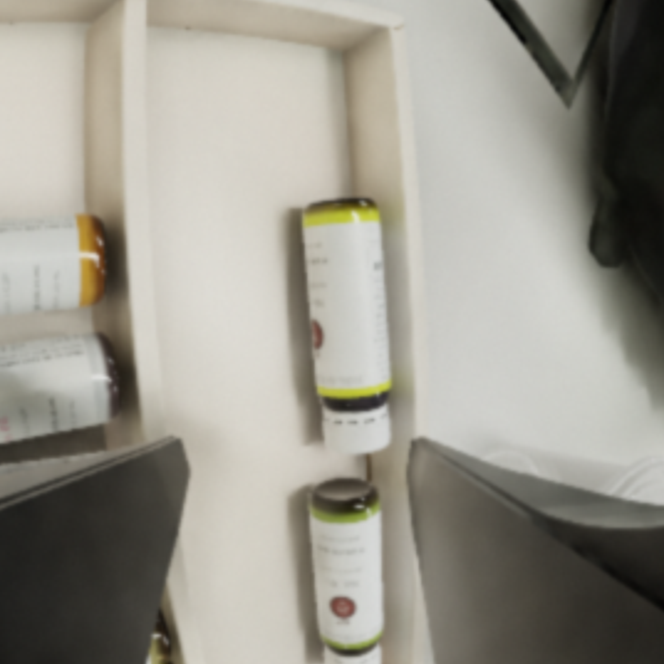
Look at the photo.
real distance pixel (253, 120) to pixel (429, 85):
8 centimeters
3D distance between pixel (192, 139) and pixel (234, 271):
4 centimeters
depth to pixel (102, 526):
7 centimeters
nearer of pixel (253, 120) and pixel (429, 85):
Pixel (253, 120)
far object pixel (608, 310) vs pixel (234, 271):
Pixel (608, 310)
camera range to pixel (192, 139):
16 centimeters
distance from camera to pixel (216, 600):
17 centimeters
